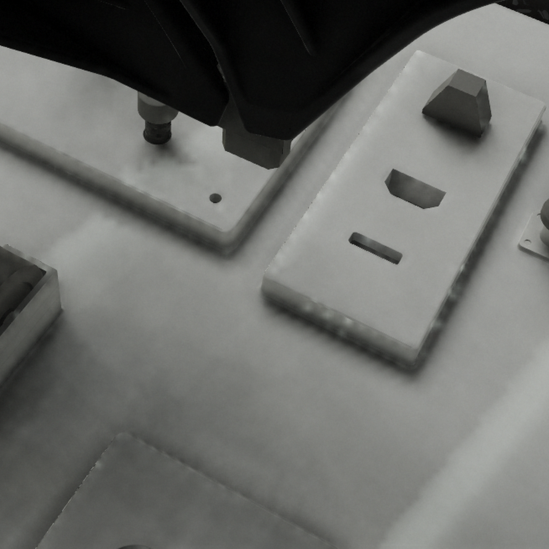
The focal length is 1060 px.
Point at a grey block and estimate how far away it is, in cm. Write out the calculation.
Position in the image: (456, 103)
Edge pixels: (436, 89), (491, 112)
Size in the image = sqrt((491 - 436)**2 + (112 - 89)**2) = 60 px
True size ~ 2.0 cm
Distance = focal length * true size / size in the image = 1060 * 2.0 / 60 = 35.3 cm
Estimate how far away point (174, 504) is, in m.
0.257
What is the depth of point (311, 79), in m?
0.218
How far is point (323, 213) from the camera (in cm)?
32.5
